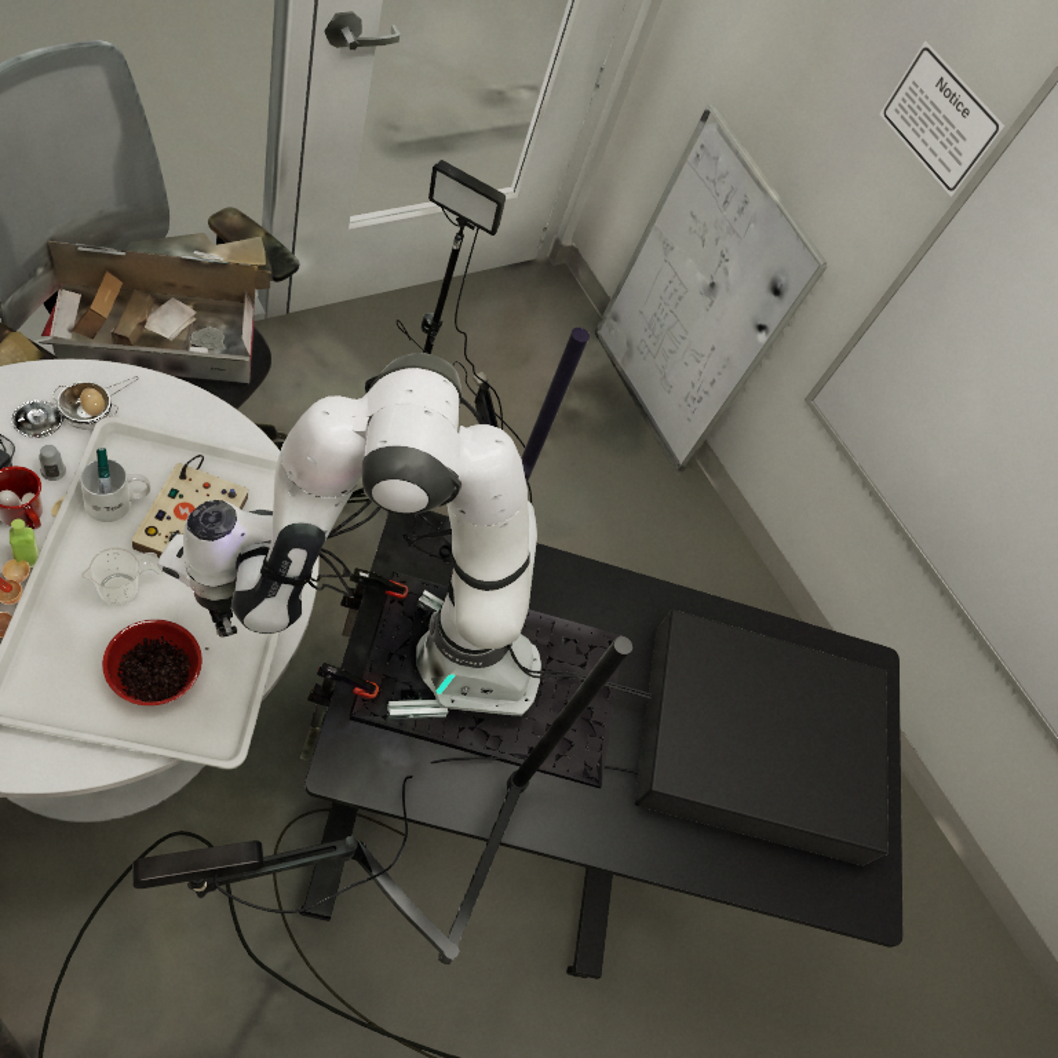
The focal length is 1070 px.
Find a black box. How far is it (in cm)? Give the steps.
Location: (712, 682)
Opposite edges: (646, 705), (886, 769)
Apparent span = sqrt((886 - 646)**2 + (769 - 705)**2) = 248 px
Physical span ~ 45.2 cm
Distance from the camera = focal length * physical span / apparent span = 1070 * 45.2 / 248 = 195.0 cm
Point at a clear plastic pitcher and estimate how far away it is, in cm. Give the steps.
Location: (120, 587)
Opposite edges: (105, 549), (137, 587)
Apparent span = sqrt((137 - 105)**2 + (587 - 549)**2) = 50 px
Physical span ~ 8.6 cm
Distance from the camera = focal length * physical span / apparent span = 1070 * 8.6 / 50 = 184.0 cm
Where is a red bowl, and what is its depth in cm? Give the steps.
Location: (146, 628)
Opposite edges: (101, 662), (202, 662)
Apparent span = 202 - 101 = 101 px
Physical span ~ 16.5 cm
Distance from the camera = focal length * physical span / apparent span = 1070 * 16.5 / 101 = 174.8 cm
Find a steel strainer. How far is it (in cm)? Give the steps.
Location: (75, 394)
Opposite edges: (80, 381), (87, 421)
Apparent span = sqrt((87 - 80)**2 + (421 - 381)**2) = 41 px
Physical span ~ 8.1 cm
Distance from the camera = focal length * physical span / apparent span = 1070 * 8.1 / 41 = 211.4 cm
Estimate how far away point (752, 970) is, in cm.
263.7
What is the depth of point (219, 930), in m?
2.385
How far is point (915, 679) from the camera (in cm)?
288.1
